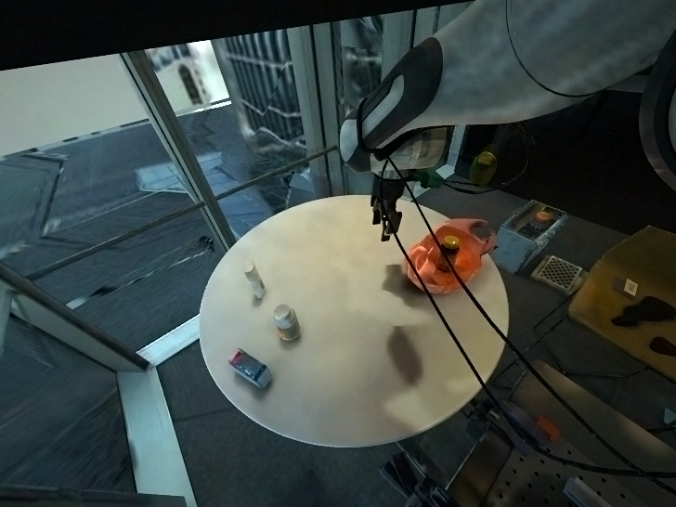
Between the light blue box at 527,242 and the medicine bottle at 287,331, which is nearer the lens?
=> The medicine bottle.
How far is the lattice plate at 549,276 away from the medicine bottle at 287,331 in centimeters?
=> 220.9cm.
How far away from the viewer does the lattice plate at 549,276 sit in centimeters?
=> 195.5cm.
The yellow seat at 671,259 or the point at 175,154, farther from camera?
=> The point at 175,154.
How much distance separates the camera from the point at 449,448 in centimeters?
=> 130.3cm.
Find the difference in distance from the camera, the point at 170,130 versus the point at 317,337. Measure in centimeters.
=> 51.1cm.
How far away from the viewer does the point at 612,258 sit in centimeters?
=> 110.6cm.
